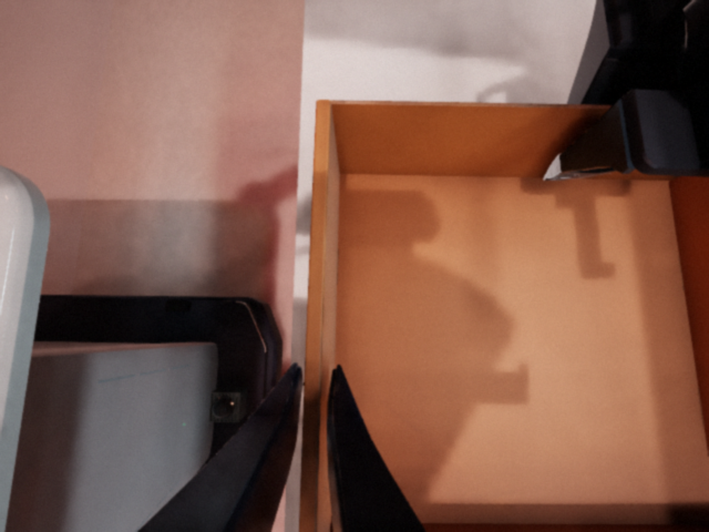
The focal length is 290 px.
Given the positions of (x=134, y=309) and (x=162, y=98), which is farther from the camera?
(x=162, y=98)

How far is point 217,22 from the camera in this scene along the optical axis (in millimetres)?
1061

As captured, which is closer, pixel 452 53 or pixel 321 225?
pixel 321 225

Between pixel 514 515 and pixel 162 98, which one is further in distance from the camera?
pixel 162 98

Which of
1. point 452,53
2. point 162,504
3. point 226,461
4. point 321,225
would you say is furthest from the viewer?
point 162,504

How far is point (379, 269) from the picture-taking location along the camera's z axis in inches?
6.39

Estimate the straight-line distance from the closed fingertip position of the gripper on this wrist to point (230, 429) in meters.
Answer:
0.803

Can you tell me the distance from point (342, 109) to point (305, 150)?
8.0cm

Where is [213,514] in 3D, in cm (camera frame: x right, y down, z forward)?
(-2.7, 4.7, 5.5)

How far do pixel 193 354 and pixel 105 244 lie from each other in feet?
1.962

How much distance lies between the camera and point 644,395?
0.155 m

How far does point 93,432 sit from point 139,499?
0.184 meters

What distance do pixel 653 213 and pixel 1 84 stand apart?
1764 mm

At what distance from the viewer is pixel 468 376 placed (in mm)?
155

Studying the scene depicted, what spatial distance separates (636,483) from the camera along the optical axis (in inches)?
5.85

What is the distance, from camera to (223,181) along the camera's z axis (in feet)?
3.211

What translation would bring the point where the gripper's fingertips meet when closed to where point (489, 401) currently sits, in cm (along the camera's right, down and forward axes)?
(8.3, 3.1, 4.9)

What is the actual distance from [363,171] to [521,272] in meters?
0.104

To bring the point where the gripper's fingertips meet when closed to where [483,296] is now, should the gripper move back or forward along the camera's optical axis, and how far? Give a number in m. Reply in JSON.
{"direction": "forward", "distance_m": 0.057}

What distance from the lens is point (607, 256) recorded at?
0.165m

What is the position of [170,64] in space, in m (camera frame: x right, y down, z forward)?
(-0.651, -0.710, 1.040)

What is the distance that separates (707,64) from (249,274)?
0.958 meters

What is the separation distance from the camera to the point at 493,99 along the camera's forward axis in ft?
0.634

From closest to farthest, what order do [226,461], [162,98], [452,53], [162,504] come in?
[226,461], [452,53], [162,504], [162,98]

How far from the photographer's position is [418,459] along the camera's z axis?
148 mm

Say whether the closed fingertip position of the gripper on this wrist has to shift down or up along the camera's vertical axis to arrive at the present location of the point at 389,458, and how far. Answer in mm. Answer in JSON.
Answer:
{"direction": "down", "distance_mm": 57}

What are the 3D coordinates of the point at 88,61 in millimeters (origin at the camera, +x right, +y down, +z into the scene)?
(-945, -725, 1045)
